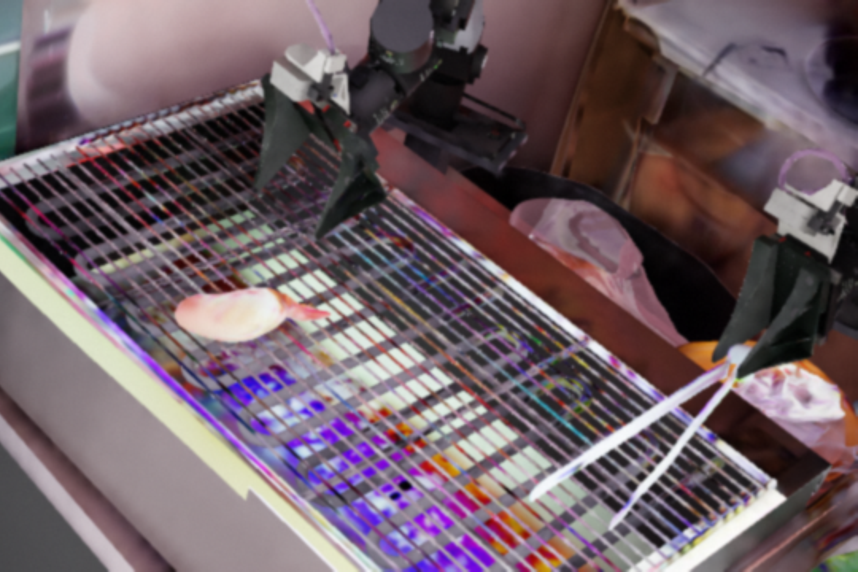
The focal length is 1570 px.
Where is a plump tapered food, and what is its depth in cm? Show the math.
Location: (248, 305)
Edges: (178, 322), (312, 306)
Size in pixels = √((312 − 178)² + (322 − 306)²) = 135 px
Actual size ≈ 13.6 cm
Depth = focal length × actual size ÷ size in pixels = 1570 × 13.6 ÷ 135 = 158.2 cm
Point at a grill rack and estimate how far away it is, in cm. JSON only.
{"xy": [388, 450], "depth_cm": 143.9}
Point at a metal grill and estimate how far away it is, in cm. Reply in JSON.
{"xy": [212, 520], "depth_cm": 143.9}
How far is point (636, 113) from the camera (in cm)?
291.2
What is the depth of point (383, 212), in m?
1.780
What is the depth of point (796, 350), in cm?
147.0
